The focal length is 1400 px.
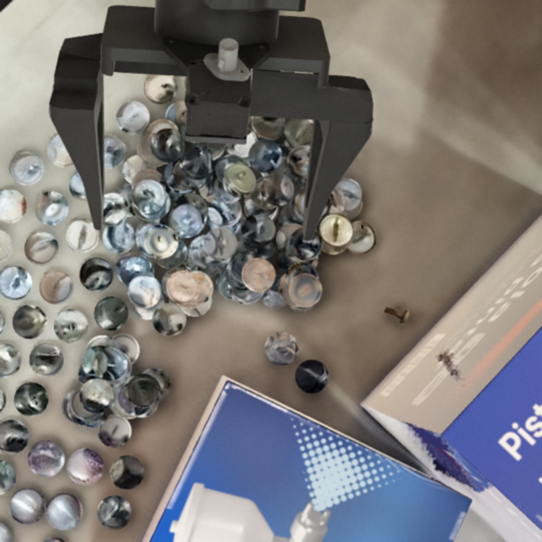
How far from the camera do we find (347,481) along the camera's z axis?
0.717 m

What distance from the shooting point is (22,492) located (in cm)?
83.1

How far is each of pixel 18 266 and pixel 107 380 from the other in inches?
3.47

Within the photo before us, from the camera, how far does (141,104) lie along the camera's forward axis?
0.848 metres

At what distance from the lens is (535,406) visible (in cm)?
57.5

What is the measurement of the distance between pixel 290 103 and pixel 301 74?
0.015 m

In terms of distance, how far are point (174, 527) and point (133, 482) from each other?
130 millimetres

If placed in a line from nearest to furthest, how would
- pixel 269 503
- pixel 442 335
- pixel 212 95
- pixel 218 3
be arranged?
pixel 212 95, pixel 218 3, pixel 269 503, pixel 442 335

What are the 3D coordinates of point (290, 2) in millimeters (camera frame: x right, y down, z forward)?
(8, -117, 611)

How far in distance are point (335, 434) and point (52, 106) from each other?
0.738 feet

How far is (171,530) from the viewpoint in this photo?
0.712m

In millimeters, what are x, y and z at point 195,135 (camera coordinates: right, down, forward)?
(-31, -54, 564)

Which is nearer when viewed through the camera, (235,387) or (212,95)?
(212,95)

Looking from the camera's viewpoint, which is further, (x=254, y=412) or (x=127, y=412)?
(x=127, y=412)

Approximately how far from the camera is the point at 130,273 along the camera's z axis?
2.759 ft

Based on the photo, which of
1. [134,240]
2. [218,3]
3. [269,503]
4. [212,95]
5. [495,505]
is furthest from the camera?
[134,240]

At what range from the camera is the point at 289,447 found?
2.352 feet

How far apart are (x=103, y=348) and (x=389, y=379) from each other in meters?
0.169

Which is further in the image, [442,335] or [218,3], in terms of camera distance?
[442,335]

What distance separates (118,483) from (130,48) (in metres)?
0.318

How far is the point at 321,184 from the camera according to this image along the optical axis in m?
0.659

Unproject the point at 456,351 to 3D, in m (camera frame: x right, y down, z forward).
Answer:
(0.094, 0.041, 0.711)

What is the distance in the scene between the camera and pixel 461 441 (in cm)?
57.3
